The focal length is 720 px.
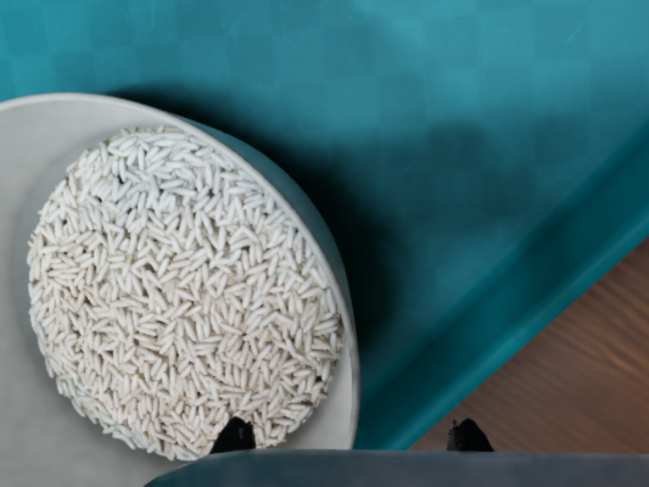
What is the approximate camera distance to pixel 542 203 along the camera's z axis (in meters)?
0.177

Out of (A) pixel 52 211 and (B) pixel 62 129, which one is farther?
(A) pixel 52 211

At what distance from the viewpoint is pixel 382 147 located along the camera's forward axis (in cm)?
18.2

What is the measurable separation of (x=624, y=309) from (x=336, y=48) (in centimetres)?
9.9

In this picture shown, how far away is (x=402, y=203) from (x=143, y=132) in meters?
0.069

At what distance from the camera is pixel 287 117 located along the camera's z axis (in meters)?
0.185

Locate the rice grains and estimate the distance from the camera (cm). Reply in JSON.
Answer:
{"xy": [281, 300], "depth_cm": 18.2}

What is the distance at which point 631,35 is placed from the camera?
0.531ft

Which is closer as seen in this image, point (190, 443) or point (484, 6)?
point (484, 6)

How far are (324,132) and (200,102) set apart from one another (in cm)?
3.4

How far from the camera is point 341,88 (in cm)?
18.0

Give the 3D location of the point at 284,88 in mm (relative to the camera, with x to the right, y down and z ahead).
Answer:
(-10, -40, 183)

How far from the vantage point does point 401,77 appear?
17.6 centimetres

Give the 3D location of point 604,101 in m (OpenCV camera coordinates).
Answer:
(0.066, -0.033, 0.167)

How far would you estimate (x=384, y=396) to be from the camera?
0.197 metres

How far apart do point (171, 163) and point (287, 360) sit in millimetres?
59

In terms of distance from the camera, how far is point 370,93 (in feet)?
0.586
